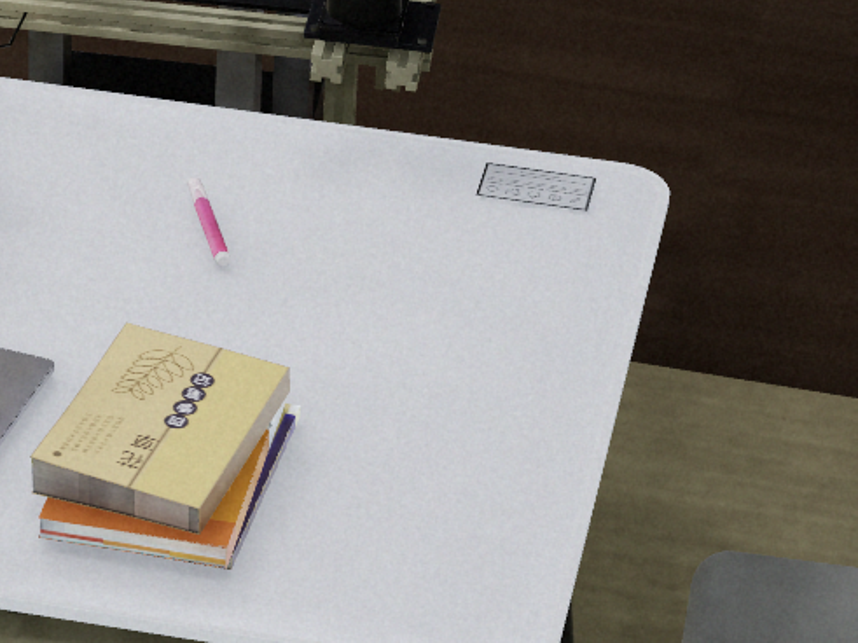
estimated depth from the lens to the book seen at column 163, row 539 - 3.04 meters.
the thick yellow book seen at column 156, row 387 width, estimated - 0.15 meters.
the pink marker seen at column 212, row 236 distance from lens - 3.44 meters.
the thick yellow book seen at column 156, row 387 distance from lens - 3.15 meters.
